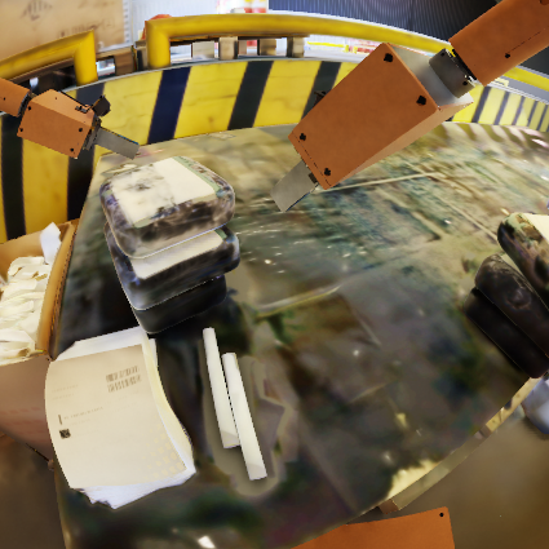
Q: what is distance of the surface at x=381, y=361 to the camera
A: Somewhere near 0.349m.
Q: is the surface at x=292, y=504 behind the dark rounded slab at x=523, y=359 depth-wise
A: No.
Q: How long would a straight line from the surface at x=292, y=504 to the dark rounded slab at x=523, y=359 be?
A: Somewhere around 0.327m.
Q: Of the surface at x=258, y=531 and the surface at x=269, y=242, which is a longer way from the camera?
A: The surface at x=269, y=242 is further away.
Q: Length of the straight line joining the surface at x=258, y=531 and the surface at x=175, y=377?
A: 0.194m or so.
